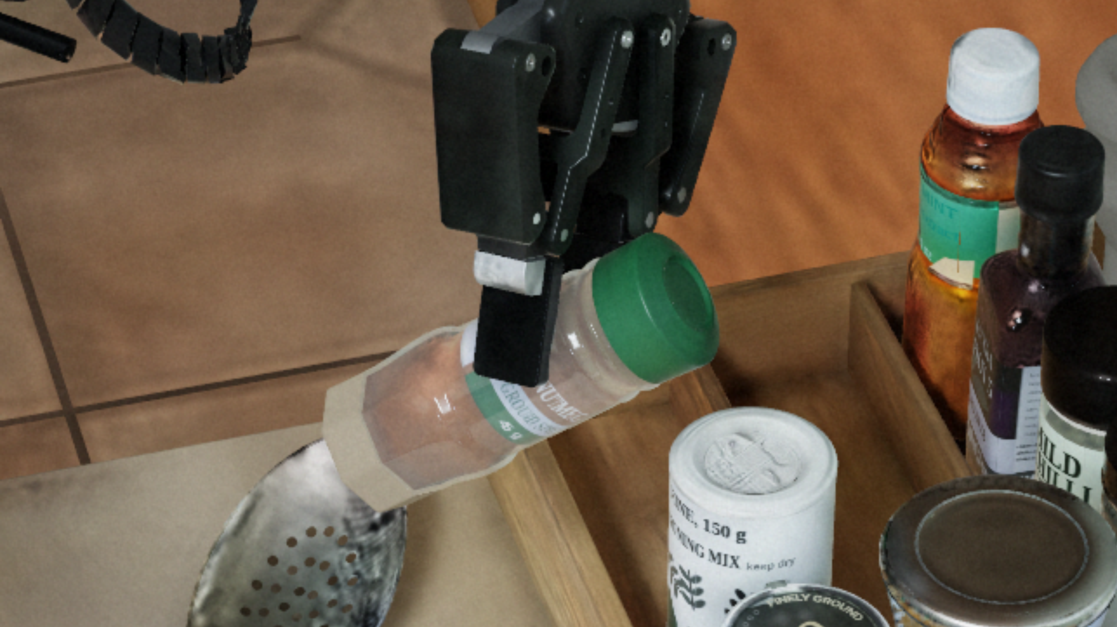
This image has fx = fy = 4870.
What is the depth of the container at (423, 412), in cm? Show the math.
Real size ~ 4.2 cm
Edge pixels: (451, 326), (512, 458)
Size in the image = sqrt((512 - 451)**2 + (458 - 326)**2) = 145 px
Depth = focal length * real size / size in the image = 4870 * 4.2 / 145 = 141.1 cm
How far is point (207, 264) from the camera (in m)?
3.225
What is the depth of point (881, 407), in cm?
163.1
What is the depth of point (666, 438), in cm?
163.2
